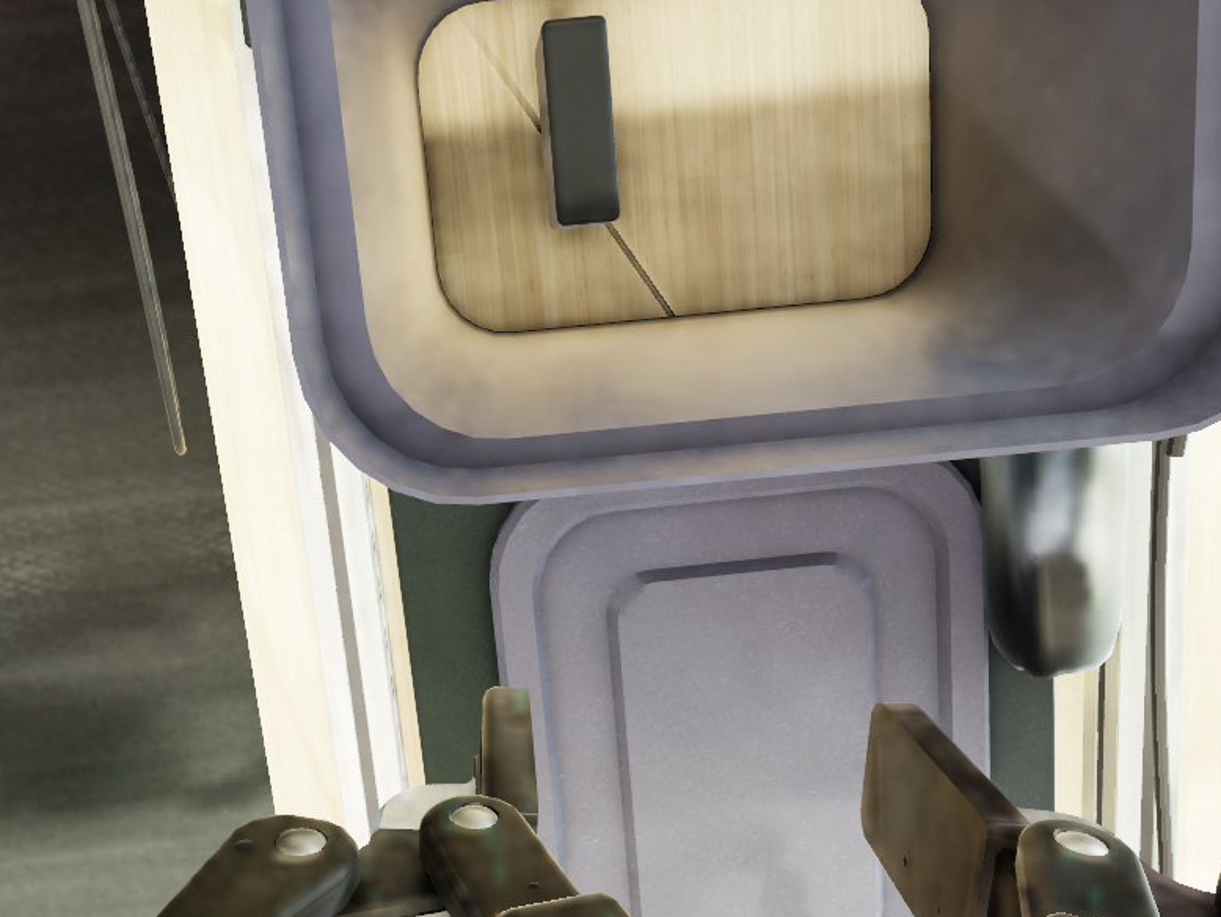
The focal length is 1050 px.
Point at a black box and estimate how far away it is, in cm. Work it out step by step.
Pixel: (586, 76)
Opposite edges: (569, 17), (584, 227)
Size in pixels = sqrt((584 - 569)**2 + (227 - 17)**2) = 211 px
Real size ~ 9.9 cm
Depth = focal length * real size / size in pixels = 1050 * 9.9 / 211 = 49.3 cm
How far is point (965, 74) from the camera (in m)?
0.55
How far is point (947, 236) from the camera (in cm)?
58.5
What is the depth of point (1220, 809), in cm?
66.8
